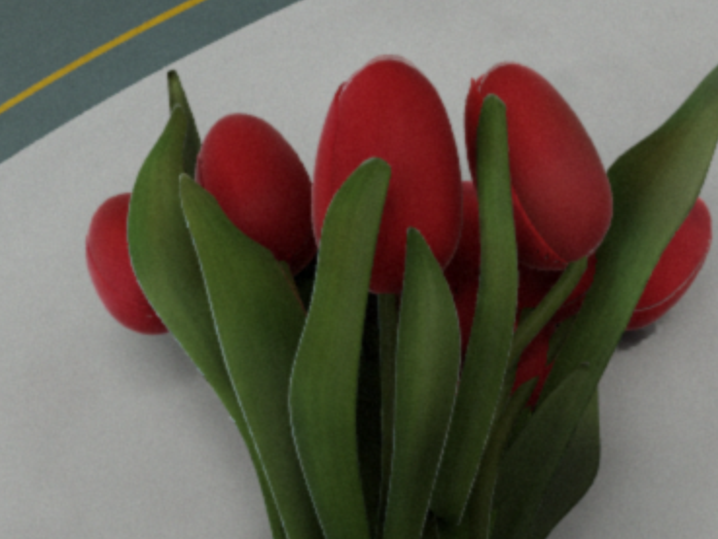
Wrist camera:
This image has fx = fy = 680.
closer to camera (the surface at (172, 446) vs the red flowers located at (392, 360)):
The red flowers located at (392, 360)
closer to camera (the surface at (629, 353) vs the surface at (715, 491)):
The surface at (715, 491)
closer to camera (the surface at (205, 131) vs the surface at (709, 489)):
The surface at (709, 489)
